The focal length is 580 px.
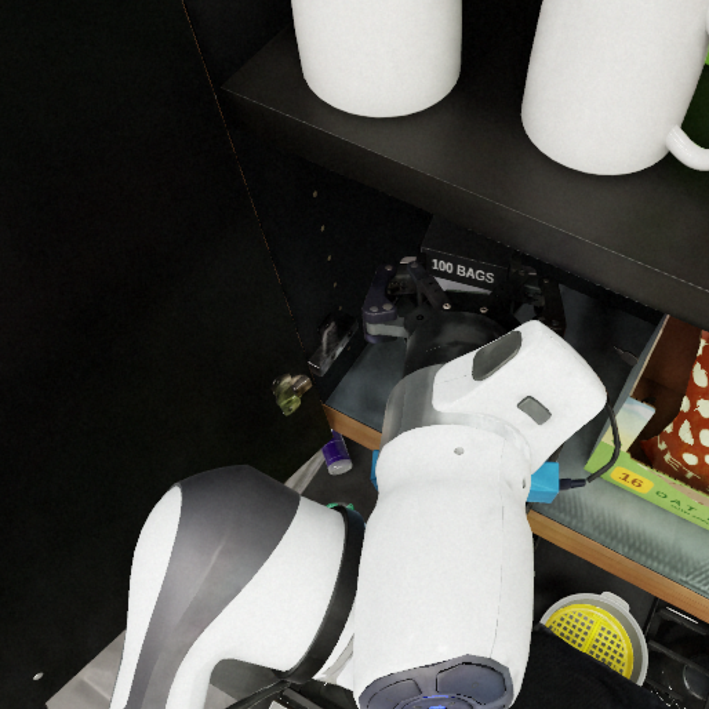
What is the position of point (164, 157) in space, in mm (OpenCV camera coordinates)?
(-89, -91, 336)

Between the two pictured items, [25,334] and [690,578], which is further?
[690,578]

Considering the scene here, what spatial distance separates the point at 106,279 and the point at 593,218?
25.3 cm

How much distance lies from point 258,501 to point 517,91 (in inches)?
9.95

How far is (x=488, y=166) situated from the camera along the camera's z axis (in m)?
0.300

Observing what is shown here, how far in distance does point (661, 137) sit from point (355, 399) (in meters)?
0.398

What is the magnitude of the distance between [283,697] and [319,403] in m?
0.583

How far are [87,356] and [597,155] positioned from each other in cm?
29.4

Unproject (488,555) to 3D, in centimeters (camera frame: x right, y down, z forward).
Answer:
(6.0, 9.0, 24.1)

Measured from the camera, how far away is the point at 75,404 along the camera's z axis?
380mm

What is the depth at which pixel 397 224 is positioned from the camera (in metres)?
0.603

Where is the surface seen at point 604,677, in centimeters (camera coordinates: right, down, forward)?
(37.0, 47.9, 74.2)

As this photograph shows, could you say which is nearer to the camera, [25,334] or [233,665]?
[25,334]

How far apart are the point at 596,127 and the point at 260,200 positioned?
8.52 inches

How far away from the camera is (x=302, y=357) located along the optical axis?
52.5 centimetres

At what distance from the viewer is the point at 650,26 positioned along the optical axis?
0.783 ft

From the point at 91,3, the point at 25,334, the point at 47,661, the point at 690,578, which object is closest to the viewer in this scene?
the point at 91,3

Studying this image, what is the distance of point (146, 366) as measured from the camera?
1.323 ft

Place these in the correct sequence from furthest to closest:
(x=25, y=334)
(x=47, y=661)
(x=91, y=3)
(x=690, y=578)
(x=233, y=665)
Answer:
(x=233, y=665) → (x=47, y=661) → (x=690, y=578) → (x=25, y=334) → (x=91, y=3)

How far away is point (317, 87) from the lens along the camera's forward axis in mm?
332

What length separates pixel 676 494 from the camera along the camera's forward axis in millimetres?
478

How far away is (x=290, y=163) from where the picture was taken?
42.4 centimetres
